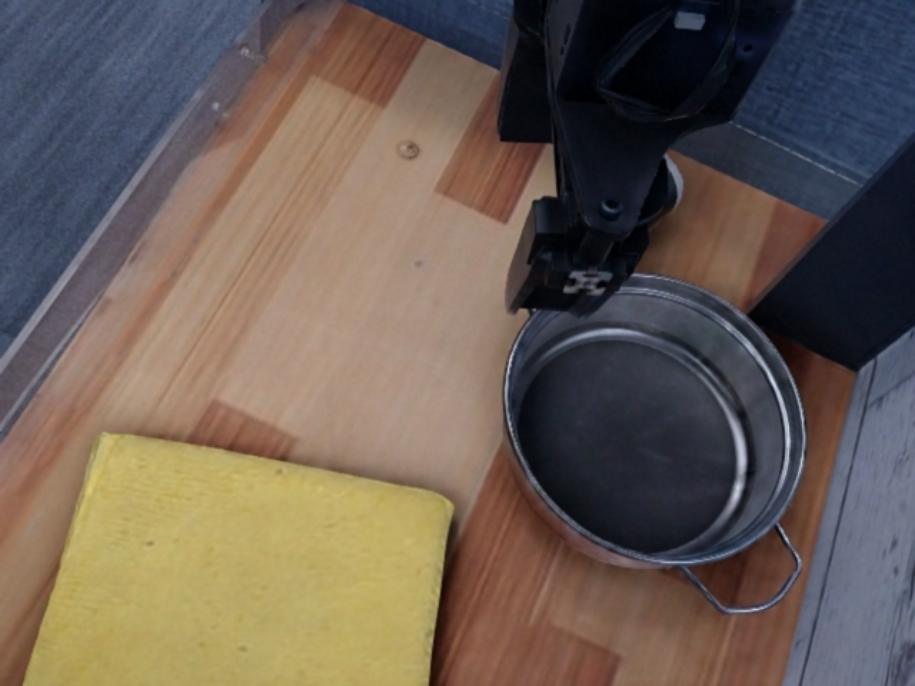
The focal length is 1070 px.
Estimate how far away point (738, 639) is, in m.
0.34
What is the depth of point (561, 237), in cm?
25.5
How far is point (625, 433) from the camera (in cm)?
36.5
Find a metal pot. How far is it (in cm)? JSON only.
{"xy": [709, 418], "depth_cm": 37.3}
